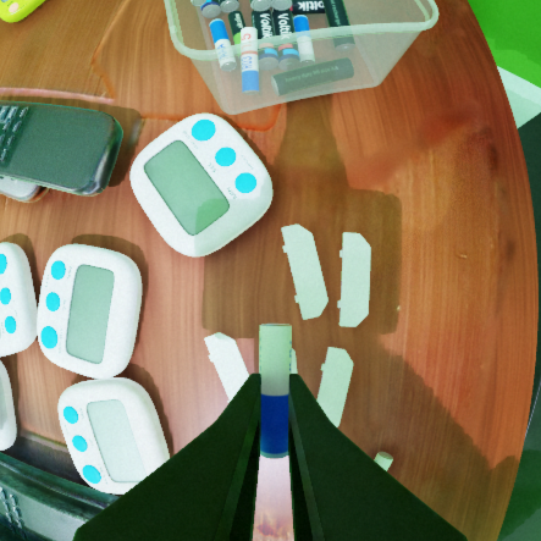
Looking down the gripper's axis, the fingertips are behind the white timer at (9,275) by 7.1 cm.
To bring the tool in line with the green timer at (22,9), nudge it left.
The green timer at (22,9) sits 17.4 cm from the camera.
Horizontally, the white timer at (9,275) is offset from the gripper to the left.
To aim directly at the green timer at (22,9), the end effector must shift, in its own camera frame, up.
